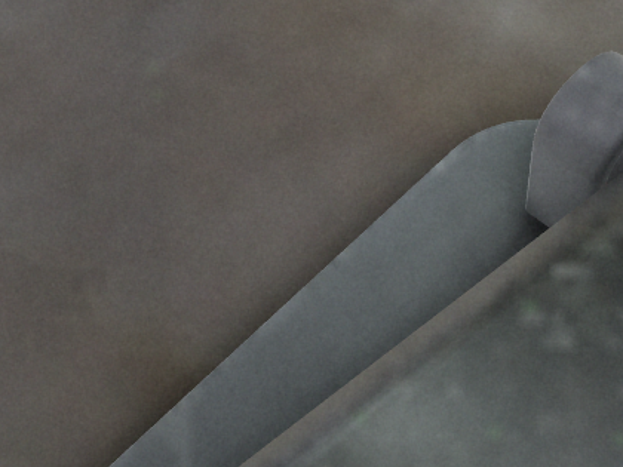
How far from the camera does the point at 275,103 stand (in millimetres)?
111

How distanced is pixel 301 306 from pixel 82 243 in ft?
0.141

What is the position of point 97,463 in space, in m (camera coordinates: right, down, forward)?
(-0.028, 0.030, 0.089)

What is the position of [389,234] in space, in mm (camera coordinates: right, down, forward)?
(10, 0, 86)

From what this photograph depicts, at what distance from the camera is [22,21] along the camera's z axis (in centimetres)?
14.0

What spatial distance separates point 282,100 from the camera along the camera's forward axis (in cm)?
11.1

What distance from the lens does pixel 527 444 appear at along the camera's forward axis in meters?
0.044

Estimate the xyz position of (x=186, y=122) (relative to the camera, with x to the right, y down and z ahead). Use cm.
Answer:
(-2.2, -1.9, 11.4)

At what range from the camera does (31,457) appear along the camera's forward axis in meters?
0.092

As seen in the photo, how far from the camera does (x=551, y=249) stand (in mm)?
55

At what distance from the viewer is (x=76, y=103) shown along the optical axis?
0.124m

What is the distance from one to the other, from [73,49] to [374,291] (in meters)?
0.085

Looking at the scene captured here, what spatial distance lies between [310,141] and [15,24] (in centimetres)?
7.8

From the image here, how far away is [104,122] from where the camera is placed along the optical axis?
119mm

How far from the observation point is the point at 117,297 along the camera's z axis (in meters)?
0.101
